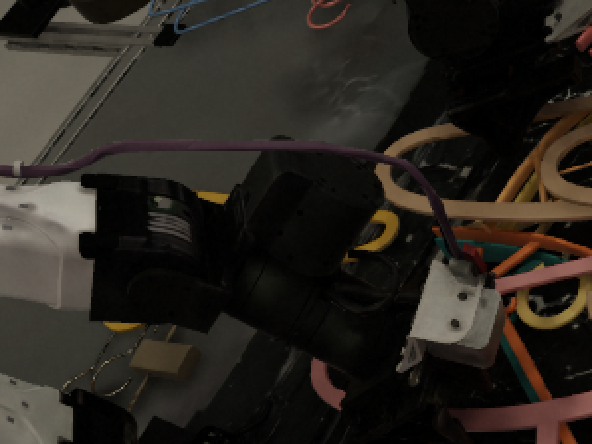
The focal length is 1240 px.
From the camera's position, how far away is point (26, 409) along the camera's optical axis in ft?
2.646

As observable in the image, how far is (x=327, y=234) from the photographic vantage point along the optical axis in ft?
2.309

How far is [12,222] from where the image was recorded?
0.694 meters

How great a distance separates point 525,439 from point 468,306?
0.635 feet

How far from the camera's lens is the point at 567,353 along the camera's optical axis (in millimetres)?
867

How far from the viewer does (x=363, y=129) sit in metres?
1.161

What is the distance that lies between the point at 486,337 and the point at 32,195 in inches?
10.48

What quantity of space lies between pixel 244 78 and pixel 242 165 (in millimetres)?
138

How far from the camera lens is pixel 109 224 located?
0.702 meters

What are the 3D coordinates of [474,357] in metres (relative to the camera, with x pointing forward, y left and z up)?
(0.686, -0.100, -0.076)

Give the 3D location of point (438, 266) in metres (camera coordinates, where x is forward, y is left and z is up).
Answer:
(0.709, -0.082, -0.026)

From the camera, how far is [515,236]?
899 mm

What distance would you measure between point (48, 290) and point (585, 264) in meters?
0.361

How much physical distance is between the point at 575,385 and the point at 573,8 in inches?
10.14

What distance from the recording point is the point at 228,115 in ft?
4.255

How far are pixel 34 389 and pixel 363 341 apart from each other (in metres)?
0.228

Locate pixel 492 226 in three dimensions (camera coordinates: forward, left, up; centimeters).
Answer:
(90.4, -14.4, -0.4)

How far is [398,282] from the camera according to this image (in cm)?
72.8
